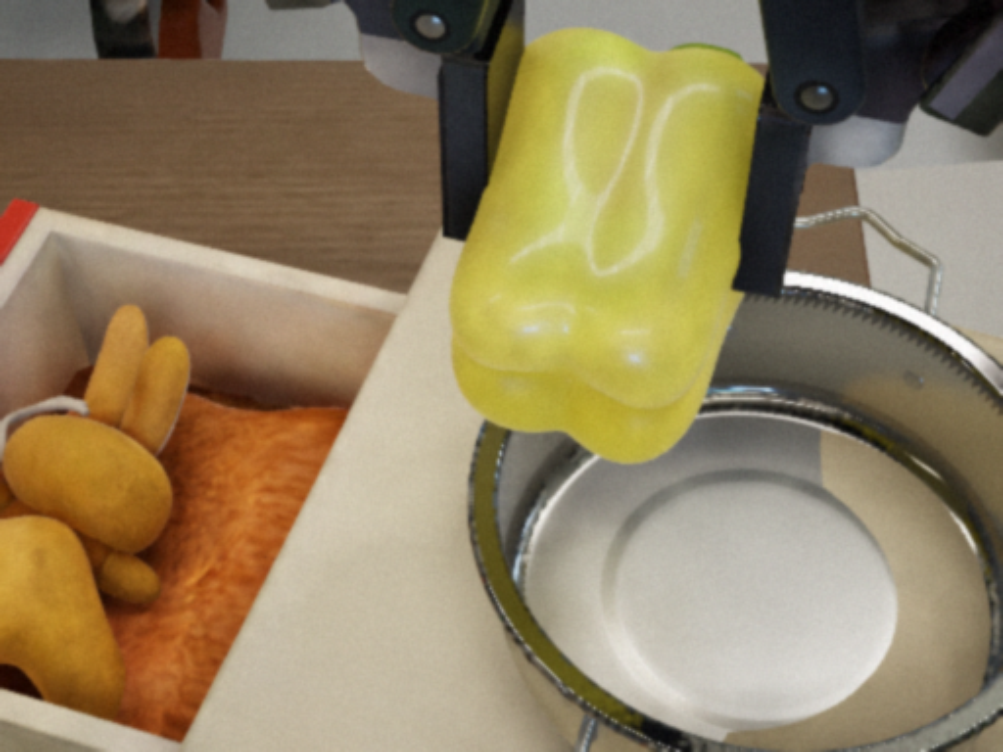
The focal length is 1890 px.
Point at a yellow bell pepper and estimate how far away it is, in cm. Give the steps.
Pixel: (657, 165)
Opposite edges: (552, 430), (673, 47)
Span in pixels = √((673 − 552)² + (430 − 47)²) = 402 px
Actual span ≈ 5.8 cm
Distance = focal length × actual span / span in pixels = 1890 × 5.8 / 402 = 27.3 cm
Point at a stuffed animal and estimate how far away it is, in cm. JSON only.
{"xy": [85, 537], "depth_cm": 37.2}
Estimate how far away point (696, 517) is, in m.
0.340
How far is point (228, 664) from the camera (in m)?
0.324
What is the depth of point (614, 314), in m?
0.254
